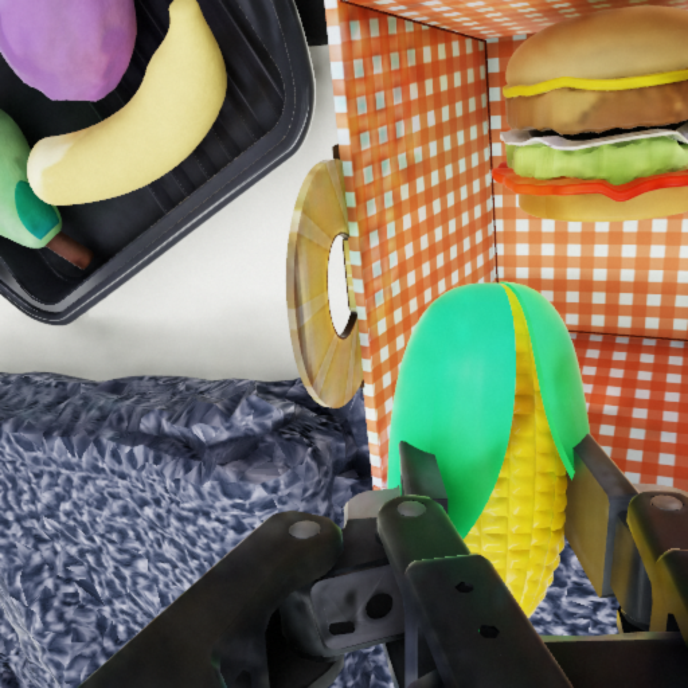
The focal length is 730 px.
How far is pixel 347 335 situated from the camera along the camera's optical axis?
24.3 centimetres

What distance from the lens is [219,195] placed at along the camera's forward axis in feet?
1.105

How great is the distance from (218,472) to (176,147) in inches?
5.86

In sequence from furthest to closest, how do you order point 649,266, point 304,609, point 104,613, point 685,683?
point 104,613 → point 649,266 → point 304,609 → point 685,683

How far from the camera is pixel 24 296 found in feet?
1.380

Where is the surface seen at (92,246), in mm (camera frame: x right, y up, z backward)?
(-142, 55, -415)

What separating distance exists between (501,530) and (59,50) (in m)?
0.265

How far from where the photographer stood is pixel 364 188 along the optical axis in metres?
0.234

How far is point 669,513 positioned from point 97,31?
0.937 feet

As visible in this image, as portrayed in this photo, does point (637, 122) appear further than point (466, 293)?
Yes

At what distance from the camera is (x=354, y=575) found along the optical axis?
4.61 inches

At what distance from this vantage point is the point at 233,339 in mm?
408

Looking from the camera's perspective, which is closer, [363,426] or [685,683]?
[685,683]

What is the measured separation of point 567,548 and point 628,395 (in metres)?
0.095

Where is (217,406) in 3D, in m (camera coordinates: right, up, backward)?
(-0.060, -0.030, -0.350)

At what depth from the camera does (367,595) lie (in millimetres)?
119

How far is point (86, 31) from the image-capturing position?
300 millimetres
